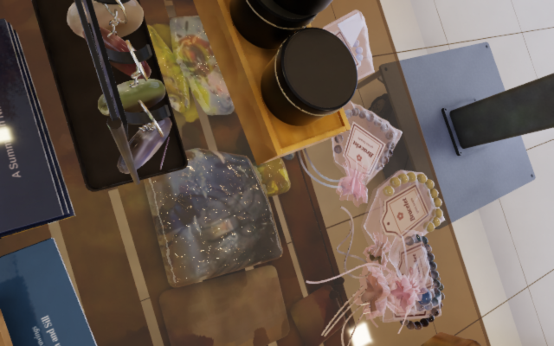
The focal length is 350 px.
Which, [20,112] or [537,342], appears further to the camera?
[537,342]

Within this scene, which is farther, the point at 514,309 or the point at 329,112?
the point at 514,309

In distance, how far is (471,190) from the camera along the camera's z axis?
120.0cm

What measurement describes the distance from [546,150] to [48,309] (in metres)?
2.322

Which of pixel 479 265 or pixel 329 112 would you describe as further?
pixel 479 265

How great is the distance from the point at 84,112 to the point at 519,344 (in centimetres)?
201.5

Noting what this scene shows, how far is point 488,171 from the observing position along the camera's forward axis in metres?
1.247

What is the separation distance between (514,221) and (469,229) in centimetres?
31.8

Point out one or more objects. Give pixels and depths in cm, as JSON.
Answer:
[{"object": "wooden tray", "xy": [241, 73], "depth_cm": 28.8}, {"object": "packaged bead bracelet", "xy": [386, 221], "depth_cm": 35.0}]

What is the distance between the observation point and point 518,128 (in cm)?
101.0

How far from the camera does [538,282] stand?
1.702 metres

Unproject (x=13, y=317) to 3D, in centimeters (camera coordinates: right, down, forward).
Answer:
(-17.9, 9.8, 23.4)

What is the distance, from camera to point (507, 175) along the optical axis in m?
1.284

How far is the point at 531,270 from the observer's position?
1.696 m

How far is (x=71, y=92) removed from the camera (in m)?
0.274

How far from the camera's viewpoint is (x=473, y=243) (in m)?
1.571

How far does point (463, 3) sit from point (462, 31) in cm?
16.8

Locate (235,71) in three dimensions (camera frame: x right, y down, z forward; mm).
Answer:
(-36, -88, 298)
